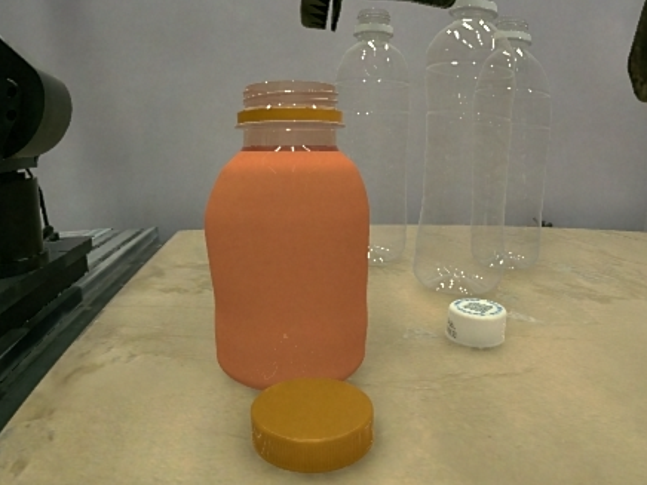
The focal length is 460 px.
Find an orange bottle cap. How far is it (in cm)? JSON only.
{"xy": [309, 407], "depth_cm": 14.2}
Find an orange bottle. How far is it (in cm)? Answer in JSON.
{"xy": [313, 284], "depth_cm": 15.5}
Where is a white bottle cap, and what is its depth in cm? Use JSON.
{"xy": [468, 331], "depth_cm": 21.4}
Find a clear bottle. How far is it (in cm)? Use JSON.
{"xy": [478, 49], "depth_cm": 23.4}
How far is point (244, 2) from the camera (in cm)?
46.8
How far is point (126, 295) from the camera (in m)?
0.28
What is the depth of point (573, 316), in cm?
25.9
